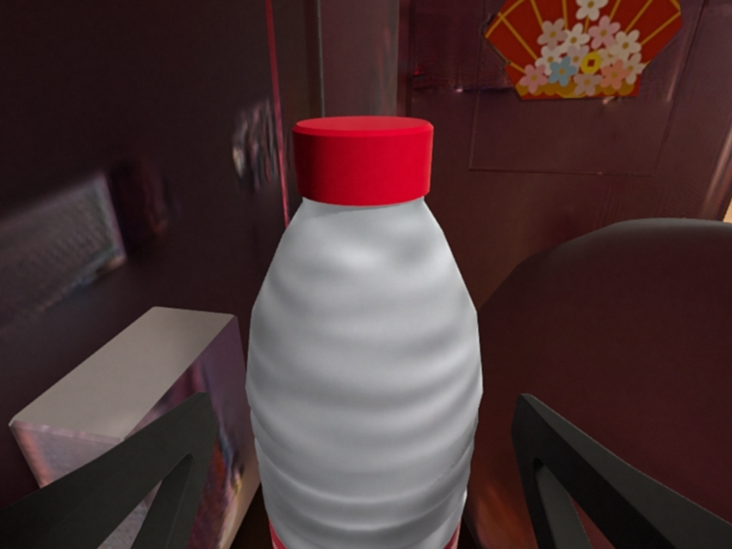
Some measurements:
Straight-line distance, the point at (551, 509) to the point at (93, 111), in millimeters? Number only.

225

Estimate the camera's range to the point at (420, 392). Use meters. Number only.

0.086

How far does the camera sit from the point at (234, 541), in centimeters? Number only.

20.7

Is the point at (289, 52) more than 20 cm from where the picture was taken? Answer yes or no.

yes

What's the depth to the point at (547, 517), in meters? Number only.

0.090

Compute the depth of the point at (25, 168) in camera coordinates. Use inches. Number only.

6.1

